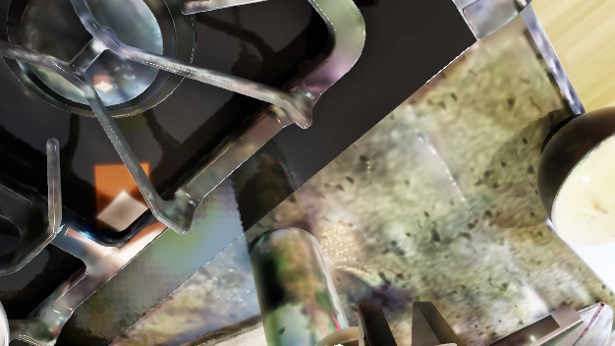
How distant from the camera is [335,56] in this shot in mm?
302

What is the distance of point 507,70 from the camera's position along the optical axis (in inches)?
14.69

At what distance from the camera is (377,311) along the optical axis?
157 millimetres

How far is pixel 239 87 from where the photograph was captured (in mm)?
270

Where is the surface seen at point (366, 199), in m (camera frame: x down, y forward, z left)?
(0.021, 0.412, -0.047)

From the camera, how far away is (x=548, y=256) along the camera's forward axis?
1.668ft

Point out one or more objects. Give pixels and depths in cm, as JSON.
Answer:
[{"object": "stove grate", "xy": [71, 237], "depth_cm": 32.8}, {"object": "bowl", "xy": [603, 158], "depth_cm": 42.9}]

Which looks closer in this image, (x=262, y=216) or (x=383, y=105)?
(x=383, y=105)

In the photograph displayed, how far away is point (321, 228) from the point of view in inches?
16.47

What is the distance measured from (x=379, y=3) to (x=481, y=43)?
8.3cm

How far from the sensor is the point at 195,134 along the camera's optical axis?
13.38 inches

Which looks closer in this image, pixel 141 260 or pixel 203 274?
pixel 141 260

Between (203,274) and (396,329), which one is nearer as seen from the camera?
(203,274)

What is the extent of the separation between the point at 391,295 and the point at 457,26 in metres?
0.26

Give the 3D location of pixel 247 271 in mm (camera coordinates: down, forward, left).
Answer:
(82, 426, 50)

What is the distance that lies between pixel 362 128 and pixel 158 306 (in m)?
0.22

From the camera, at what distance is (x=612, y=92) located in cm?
163.5

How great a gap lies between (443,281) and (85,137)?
34.2cm
